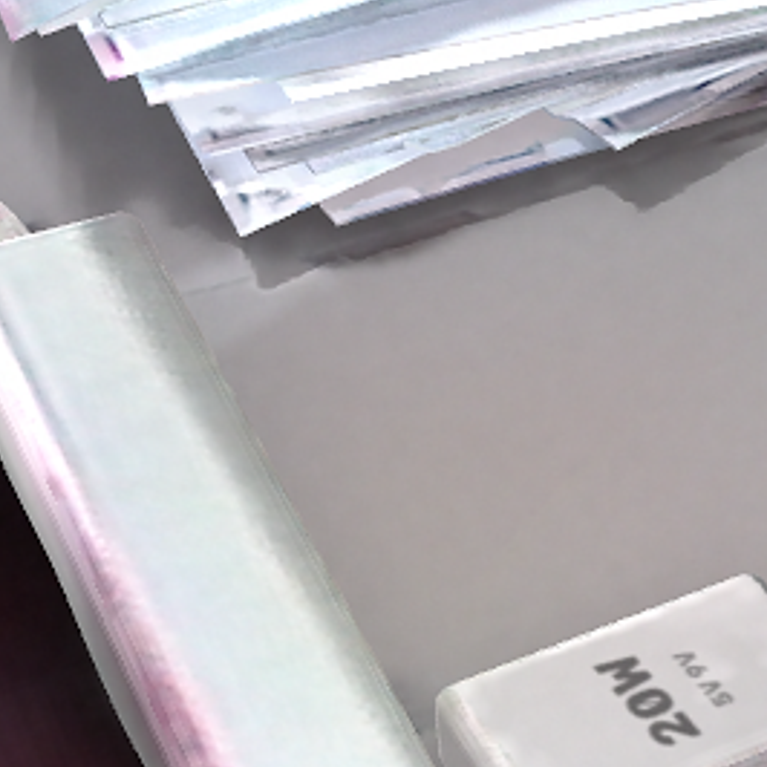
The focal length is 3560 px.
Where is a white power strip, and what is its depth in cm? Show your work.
Location: (145, 413)
Endpoints: (110, 698), (334, 578)
Apparent span = sqrt((334 - 110)^2 + (698 - 578)^2) = 254 px
Actual span ≈ 4.0 cm
Depth = focal length * actual span / apparent span = 3560 * 4.0 / 254 = 56.1 cm
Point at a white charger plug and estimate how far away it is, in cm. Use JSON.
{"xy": [722, 722], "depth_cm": 54.5}
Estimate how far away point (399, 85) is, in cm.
66.8
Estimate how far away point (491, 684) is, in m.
0.553
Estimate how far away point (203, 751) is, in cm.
53.0
